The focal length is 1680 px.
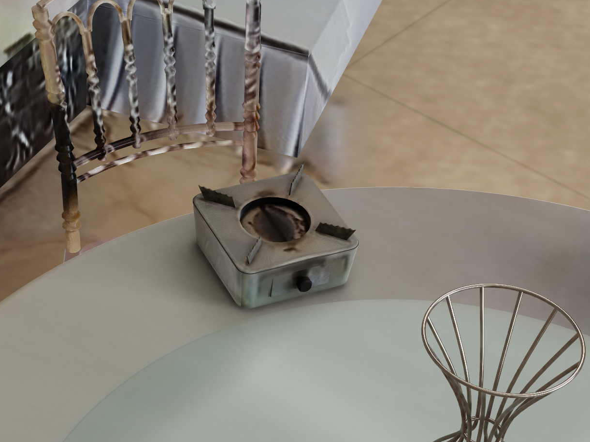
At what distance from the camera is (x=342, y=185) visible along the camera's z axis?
3.647 metres

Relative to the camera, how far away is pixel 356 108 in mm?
3877

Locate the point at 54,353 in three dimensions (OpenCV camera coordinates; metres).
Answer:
(-0.299, 0.165, 2.092)

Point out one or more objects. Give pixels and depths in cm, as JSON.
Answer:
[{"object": "chair", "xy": [124, 6], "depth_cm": 263.4}, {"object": "grey stove", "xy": [289, 247], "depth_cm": 217.5}, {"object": "wire frame decoration", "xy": [530, 396], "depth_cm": 150.4}]

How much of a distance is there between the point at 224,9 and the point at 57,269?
1.528 meters

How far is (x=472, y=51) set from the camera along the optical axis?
4.110 m

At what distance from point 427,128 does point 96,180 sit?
0.780m

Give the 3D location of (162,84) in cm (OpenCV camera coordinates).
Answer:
(-29.2, -30.2, 369.9)

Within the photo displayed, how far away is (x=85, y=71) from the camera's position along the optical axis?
12.211ft

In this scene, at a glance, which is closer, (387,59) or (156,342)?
(156,342)

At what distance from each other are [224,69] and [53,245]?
0.551 metres

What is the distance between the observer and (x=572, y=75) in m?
4.063

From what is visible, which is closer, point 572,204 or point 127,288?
point 127,288

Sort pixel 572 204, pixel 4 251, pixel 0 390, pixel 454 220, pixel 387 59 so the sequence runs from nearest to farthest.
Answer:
pixel 0 390
pixel 454 220
pixel 4 251
pixel 572 204
pixel 387 59

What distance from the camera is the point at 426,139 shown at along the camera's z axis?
12.489 ft

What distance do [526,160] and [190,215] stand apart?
5.245 ft

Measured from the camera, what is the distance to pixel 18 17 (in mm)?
3359

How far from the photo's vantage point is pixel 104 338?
212.1cm
